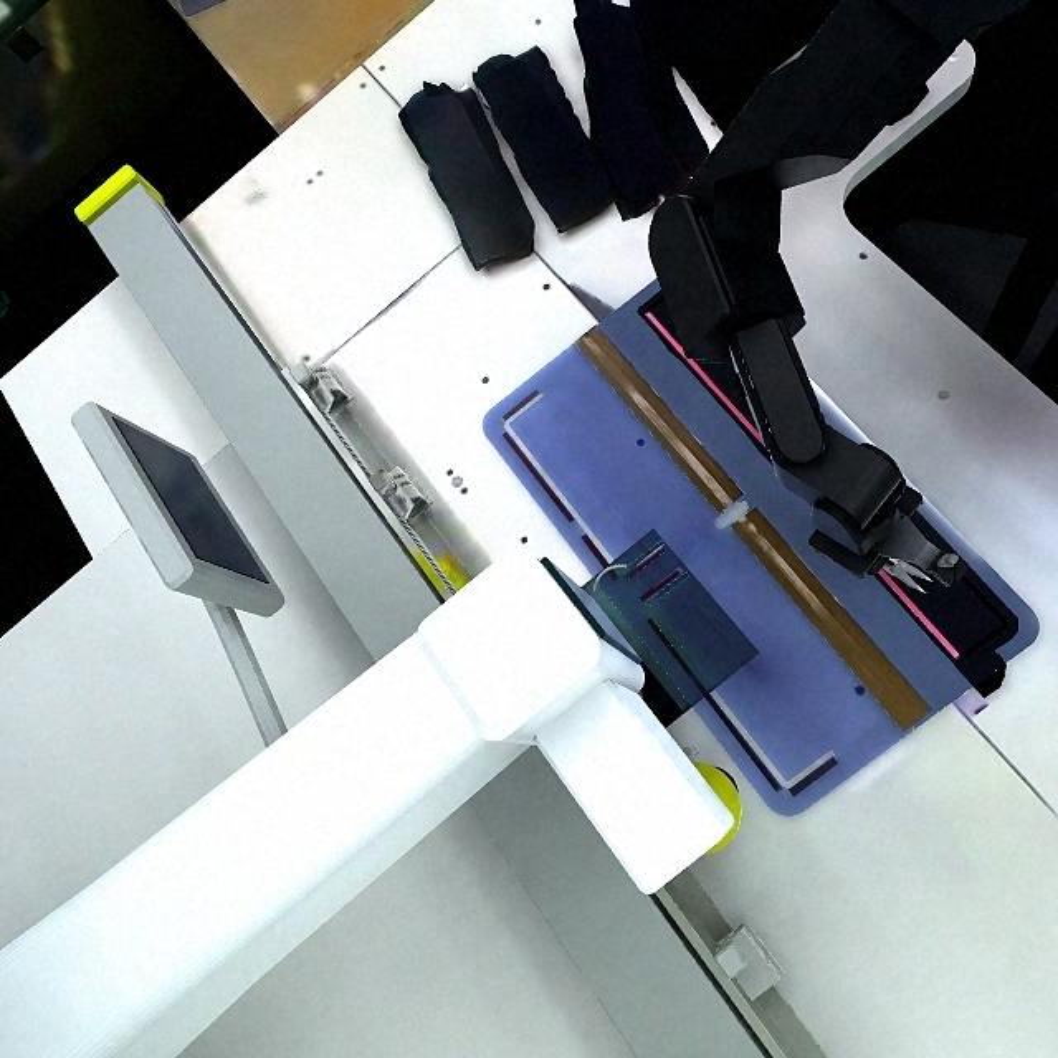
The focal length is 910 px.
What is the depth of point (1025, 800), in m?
0.942
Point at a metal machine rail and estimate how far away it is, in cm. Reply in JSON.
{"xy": [400, 559], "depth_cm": 111.3}
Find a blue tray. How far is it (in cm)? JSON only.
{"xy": [756, 627], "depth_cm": 105.4}
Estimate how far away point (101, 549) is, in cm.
132.7
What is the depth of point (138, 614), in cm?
128.3
